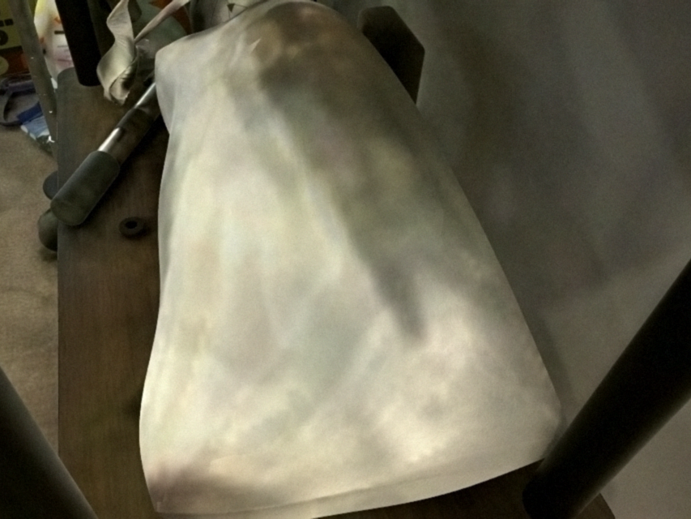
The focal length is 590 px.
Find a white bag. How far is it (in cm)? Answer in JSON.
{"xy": [339, 216], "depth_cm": 30.4}
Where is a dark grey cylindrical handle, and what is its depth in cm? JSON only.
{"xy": [85, 181], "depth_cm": 47.2}
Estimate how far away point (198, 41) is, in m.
0.480
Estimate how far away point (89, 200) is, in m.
0.469
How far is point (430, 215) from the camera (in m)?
0.301
